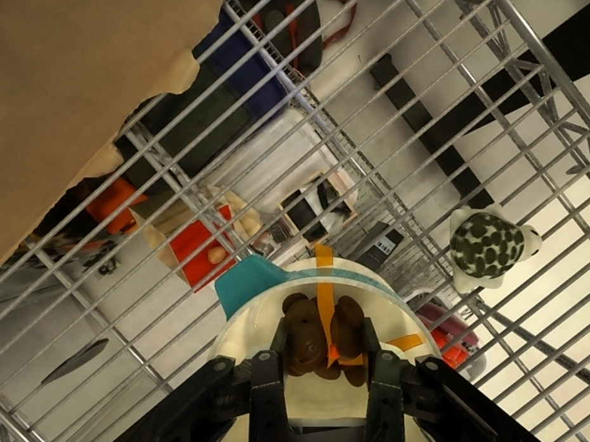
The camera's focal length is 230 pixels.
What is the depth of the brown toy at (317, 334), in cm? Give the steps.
Physical size ≈ 4.4 cm
Edge pixels: (288, 335), (360, 334)
Size in the image = √((360 − 288)² + (335 − 334)²) = 72 px
Distance = focal length × physical size / size in the image = 230 × 4.4 / 72 = 14.1 cm
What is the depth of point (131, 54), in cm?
14.9
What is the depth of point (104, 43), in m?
0.141
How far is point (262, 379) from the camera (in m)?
0.095
